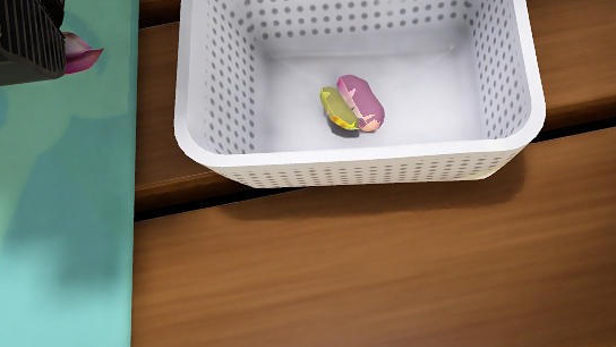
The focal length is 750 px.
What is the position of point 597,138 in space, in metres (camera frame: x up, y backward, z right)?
(0.011, -0.235, 0.090)

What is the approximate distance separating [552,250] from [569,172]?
2.6 centimetres

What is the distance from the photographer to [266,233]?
0.757 ft

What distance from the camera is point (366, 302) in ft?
0.716

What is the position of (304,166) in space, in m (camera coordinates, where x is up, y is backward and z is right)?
(0.002, -0.196, -0.001)

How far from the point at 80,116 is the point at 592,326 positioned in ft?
0.566

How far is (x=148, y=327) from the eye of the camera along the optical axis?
0.221 metres

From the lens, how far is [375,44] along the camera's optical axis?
249mm

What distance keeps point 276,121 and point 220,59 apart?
0.028 meters

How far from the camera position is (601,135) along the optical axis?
235 millimetres

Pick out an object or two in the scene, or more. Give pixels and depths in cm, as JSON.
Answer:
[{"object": "purple rounded chunk", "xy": [356, 101], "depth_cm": 23.5}, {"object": "magenta bloom", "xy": [83, 60], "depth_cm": 18.1}]

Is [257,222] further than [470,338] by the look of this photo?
Yes

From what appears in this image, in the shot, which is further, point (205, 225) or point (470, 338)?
point (205, 225)

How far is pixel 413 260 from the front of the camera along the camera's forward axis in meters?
0.223

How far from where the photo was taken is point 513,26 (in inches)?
8.32

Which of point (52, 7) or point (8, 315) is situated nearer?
point (52, 7)

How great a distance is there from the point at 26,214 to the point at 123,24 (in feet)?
0.250

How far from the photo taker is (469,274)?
0.219 meters
